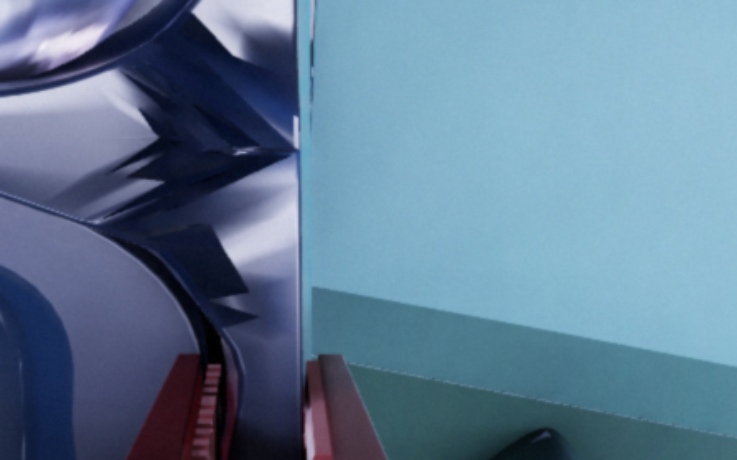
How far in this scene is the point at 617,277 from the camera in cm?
61.7

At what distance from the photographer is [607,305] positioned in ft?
2.03

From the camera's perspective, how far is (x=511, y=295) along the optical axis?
614 mm

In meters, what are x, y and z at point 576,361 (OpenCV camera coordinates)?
(0.104, 0.067, 0.624)

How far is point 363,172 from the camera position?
597 mm

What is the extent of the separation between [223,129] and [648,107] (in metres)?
0.47

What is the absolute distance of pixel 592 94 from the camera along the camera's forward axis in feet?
1.97

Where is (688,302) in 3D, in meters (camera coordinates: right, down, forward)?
(0.159, 0.036, 0.622)

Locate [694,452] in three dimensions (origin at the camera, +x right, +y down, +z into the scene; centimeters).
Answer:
(16.6, 11.3, 63.6)

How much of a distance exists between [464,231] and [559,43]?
0.335ft

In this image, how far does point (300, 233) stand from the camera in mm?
163

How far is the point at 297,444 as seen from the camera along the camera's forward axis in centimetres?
16.7

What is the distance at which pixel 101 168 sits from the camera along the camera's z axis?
181 mm

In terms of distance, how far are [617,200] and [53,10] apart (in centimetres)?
45.4

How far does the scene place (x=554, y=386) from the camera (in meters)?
0.62
